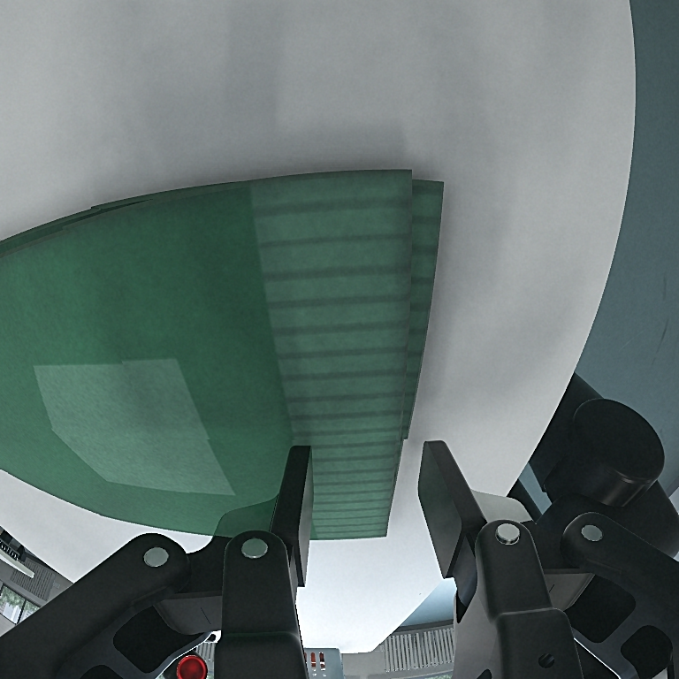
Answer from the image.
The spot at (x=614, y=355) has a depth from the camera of 103.1 cm.
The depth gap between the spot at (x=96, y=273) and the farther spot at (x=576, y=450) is 18.2 cm.
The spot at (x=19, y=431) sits 10.3 cm from the camera.
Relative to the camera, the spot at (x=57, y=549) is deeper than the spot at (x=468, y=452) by 12.2 cm.
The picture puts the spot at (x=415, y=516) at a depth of 14.3 cm.
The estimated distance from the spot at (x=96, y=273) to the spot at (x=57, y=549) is 42.6 cm.
